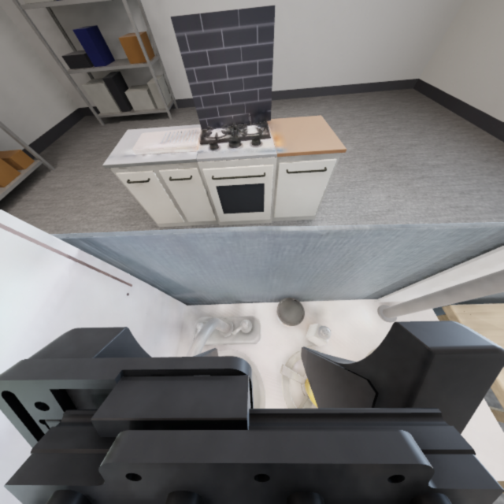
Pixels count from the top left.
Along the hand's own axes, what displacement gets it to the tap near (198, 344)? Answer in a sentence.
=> Using the gripper's own axes, the move from the fingertips to the tap near (198, 344) is 8.7 cm left, 7.5 cm down and 7.3 cm forward.
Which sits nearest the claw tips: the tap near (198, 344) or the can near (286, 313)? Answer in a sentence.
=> Of the tap near (198, 344) and the can near (286, 313), the one the claw is nearest to is the tap.
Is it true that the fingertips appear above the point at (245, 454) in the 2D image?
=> Yes.
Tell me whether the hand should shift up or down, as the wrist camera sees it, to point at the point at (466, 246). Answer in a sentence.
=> For the fingers to point right at the point at (466, 246), the wrist-cam view says move up.
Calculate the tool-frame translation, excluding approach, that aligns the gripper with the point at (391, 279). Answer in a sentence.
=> The sideways and vertical offset from the gripper's axis to the point at (391, 279) is 24.5 cm right and 1.0 cm down.
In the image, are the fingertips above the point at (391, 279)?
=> No.
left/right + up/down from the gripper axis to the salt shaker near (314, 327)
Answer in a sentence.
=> In the gripper frame, pointing the fingers straight at the salt shaker near (314, 327) calls for a shift of 12.4 cm right and 13.0 cm down.
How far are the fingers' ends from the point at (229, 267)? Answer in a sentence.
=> The point at (229, 267) lies roughly 12.9 cm from the fingertips.
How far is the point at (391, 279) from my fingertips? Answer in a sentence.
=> The point at (391, 279) sits 29.1 cm from the gripper's fingertips.
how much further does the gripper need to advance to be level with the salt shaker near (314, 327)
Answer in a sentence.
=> The axial distance from the jaws to the salt shaker near (314, 327) is 16.6 cm.
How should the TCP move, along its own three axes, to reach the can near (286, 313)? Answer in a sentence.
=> The fingertips will meet the can near (286, 313) after a gripper-frame move of 7.0 cm right, 12.1 cm down and 20.0 cm forward.
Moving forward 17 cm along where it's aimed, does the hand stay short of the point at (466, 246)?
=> No.
